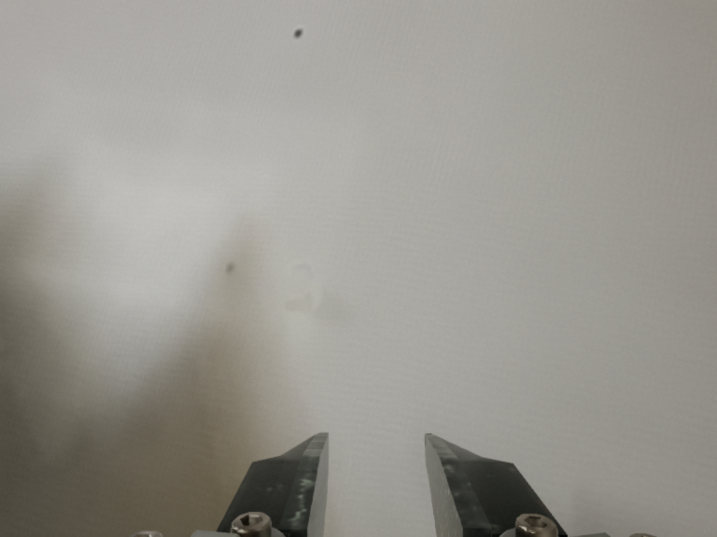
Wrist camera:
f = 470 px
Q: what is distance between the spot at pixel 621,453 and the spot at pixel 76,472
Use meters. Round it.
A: Straight line: 0.23 meters.
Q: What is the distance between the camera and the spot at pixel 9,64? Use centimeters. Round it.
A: 31 centimeters or so.
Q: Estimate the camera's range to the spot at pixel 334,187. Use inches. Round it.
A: 10 inches.
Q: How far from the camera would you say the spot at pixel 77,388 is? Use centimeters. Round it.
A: 22 centimeters.
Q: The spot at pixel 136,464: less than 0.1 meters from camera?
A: No
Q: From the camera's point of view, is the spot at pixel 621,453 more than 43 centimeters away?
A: No
